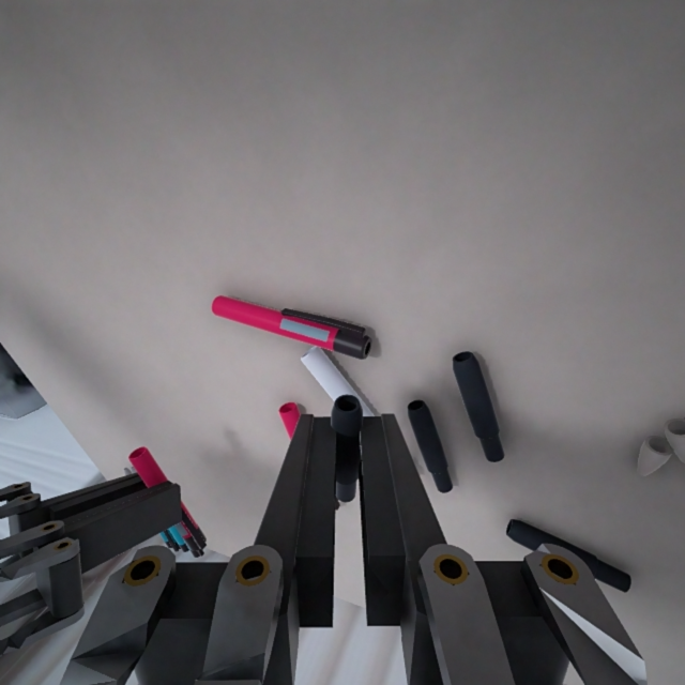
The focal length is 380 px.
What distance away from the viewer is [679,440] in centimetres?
12.2

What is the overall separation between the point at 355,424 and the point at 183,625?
2.55 inches

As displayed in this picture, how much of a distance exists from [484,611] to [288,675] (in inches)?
1.56

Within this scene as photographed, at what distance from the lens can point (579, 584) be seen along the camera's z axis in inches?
2.59

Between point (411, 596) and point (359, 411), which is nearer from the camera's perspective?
point (411, 596)

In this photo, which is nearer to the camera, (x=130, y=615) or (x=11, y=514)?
(x=130, y=615)

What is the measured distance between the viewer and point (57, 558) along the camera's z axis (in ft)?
0.500

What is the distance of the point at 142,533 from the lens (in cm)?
20.3

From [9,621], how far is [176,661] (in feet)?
0.501

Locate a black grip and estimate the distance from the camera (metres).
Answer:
(421,412), 0.165 metres

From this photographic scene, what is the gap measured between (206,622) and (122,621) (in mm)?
13

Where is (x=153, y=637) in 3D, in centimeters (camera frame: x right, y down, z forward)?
(-3.3, 5.2, 6.7)

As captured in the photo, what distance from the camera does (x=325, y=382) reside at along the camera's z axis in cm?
17.8

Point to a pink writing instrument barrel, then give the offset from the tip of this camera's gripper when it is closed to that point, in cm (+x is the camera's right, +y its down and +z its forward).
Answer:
[343, 338], offset (-0.1, -3.7, 3.3)

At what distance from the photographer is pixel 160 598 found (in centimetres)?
6.4

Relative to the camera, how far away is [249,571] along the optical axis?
0.230 ft

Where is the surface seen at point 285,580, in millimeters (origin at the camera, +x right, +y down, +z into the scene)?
(-11, 45, 72)

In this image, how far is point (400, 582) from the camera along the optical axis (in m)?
0.080

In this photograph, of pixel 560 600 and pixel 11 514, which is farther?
pixel 11 514
